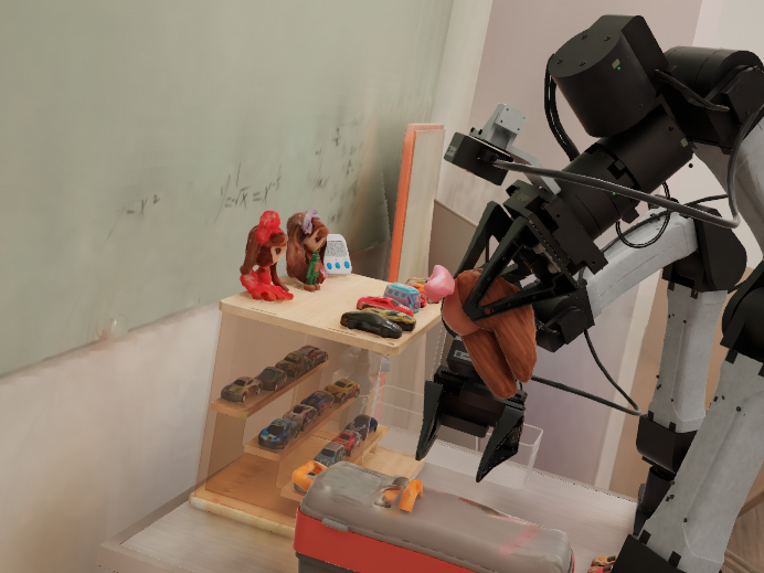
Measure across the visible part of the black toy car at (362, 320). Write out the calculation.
True size: about 7.0 cm
Edge pixels: (341, 315), (402, 331)
Size in the image = sqrt((402 - 341)^2 + (331 - 315)^2) = 63 px
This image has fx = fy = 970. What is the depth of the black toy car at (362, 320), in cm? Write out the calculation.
Distance = focal length * true size / size in the image = 970 * 7.0 / 63 = 107.8 cm
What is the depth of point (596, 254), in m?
0.693
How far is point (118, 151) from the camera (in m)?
1.105
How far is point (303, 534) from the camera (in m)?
0.925
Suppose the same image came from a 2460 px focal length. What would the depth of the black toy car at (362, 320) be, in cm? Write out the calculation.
Distance = focal length * true size / size in the image = 2460 * 7.0 / 63 = 273.3 cm
